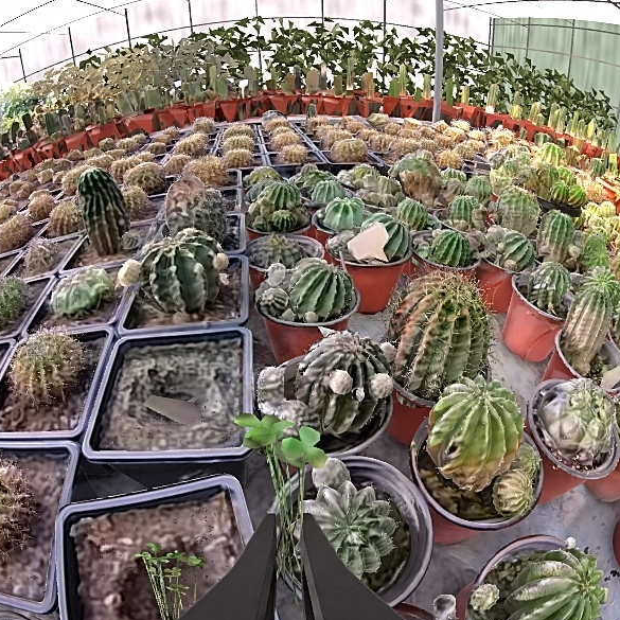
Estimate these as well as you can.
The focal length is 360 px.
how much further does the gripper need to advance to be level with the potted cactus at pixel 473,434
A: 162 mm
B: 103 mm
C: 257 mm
B
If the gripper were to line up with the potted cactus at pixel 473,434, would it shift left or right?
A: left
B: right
B
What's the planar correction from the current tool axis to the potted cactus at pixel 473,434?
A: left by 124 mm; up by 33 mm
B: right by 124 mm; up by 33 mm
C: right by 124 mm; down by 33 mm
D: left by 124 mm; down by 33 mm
C
